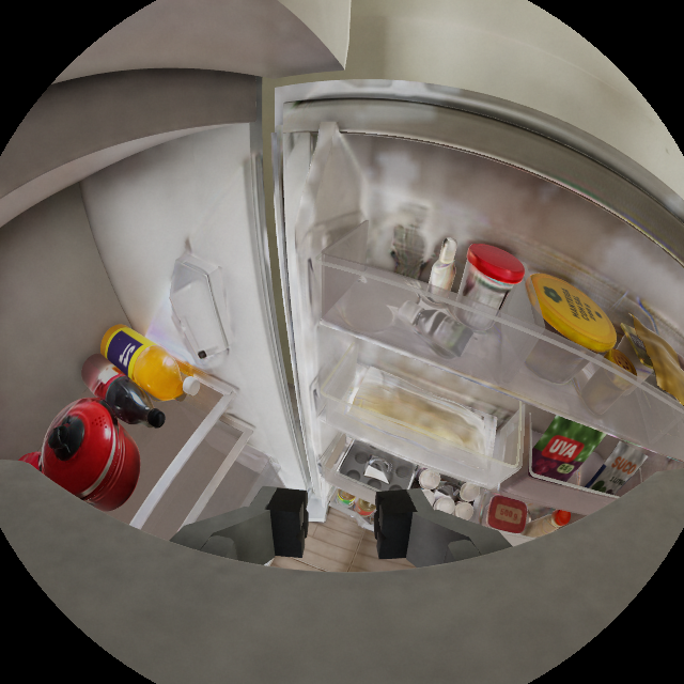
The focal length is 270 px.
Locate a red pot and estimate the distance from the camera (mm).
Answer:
(125, 460), 284 mm

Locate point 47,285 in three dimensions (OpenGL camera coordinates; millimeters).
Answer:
(-567, 108, -281)

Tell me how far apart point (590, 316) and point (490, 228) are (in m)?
0.125

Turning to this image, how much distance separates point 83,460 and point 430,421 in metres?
0.474

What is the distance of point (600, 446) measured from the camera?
27.8cm

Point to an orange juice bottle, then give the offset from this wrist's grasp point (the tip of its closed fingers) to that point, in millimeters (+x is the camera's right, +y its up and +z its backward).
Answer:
(139, 353), offset (-370, 35, -314)

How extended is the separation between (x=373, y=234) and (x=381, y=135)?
0.133m

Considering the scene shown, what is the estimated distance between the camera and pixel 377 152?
21.4cm

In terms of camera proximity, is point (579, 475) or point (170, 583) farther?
point (579, 475)

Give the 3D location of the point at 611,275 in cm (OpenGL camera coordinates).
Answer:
(27.4, 6.8, -16.7)

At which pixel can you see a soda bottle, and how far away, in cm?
[135,399], 35.3 cm

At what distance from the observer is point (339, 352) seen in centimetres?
34.1

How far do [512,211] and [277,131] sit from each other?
222 millimetres

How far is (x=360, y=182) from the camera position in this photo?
0.716 ft

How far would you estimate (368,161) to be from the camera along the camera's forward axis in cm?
21.4

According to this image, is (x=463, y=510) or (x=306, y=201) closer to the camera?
(x=306, y=201)

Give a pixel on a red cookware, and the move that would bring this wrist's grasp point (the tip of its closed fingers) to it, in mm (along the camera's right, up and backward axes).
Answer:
(79, 469), offset (-358, -119, -129)

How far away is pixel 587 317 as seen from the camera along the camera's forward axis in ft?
0.509

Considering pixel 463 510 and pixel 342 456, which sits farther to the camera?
pixel 342 456

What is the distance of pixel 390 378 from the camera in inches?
13.21

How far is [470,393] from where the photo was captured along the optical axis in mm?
357
